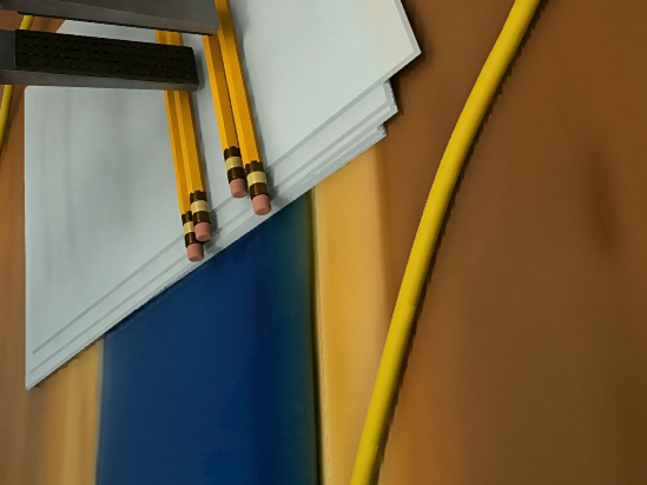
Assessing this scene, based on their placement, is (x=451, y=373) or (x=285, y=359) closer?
(x=451, y=373)

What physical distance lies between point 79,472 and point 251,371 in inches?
5.63

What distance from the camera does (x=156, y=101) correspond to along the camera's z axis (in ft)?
1.137

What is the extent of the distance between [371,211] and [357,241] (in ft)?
0.038

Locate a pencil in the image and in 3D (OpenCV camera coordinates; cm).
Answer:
(183, 198), at (-5.9, -1.9, 30.0)

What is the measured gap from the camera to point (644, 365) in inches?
6.44

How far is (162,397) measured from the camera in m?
0.317

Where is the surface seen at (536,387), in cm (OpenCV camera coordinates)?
(5.6, 3.8, 18.3)

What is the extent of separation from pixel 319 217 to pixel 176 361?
4.06 inches

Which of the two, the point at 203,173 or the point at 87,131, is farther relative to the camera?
the point at 87,131

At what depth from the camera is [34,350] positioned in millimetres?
407

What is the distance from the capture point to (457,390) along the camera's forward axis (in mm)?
202

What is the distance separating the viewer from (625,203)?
0.562 feet

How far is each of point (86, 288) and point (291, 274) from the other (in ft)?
0.502

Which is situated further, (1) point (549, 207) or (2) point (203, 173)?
(2) point (203, 173)

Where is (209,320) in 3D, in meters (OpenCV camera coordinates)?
(-0.047, 0.032, 0.299)

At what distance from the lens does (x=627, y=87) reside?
17.4cm

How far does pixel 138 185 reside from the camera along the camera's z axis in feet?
1.137
